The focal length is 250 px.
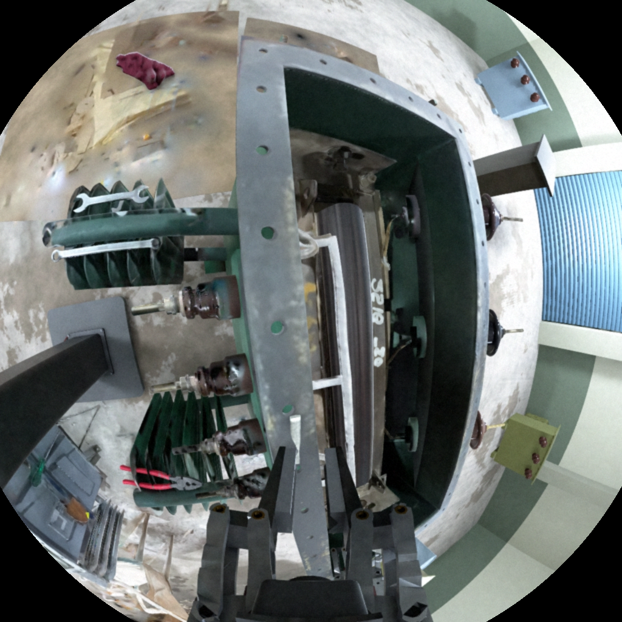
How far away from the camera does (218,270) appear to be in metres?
0.887

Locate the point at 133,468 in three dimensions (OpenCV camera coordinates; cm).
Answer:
(-37.7, 33.4, 34.9)

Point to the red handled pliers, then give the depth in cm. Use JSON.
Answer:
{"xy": [181, 479], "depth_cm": 36.6}

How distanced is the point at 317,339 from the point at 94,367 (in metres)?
0.833

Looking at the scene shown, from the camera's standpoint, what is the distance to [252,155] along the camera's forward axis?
150mm

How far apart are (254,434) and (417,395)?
0.497 meters

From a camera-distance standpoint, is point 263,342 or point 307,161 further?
point 307,161

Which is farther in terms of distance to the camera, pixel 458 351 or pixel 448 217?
pixel 458 351

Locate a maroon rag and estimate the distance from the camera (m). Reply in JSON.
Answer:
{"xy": [157, 79], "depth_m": 0.642}

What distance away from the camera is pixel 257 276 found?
0.529 feet

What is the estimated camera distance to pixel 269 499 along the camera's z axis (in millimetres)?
98

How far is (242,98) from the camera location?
13.8cm

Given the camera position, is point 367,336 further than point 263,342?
Yes

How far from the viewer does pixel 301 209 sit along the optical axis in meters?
0.349

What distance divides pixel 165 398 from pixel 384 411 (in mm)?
652

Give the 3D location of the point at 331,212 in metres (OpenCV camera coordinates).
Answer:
(0.032, -0.148, 0.349)

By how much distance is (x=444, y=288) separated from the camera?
0.376m

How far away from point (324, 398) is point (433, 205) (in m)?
0.383

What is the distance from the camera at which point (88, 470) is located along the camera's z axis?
0.634 metres

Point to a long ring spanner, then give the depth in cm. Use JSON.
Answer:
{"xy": [133, 245], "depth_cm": 31.0}

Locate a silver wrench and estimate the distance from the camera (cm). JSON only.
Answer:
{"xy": [123, 196], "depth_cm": 28.9}
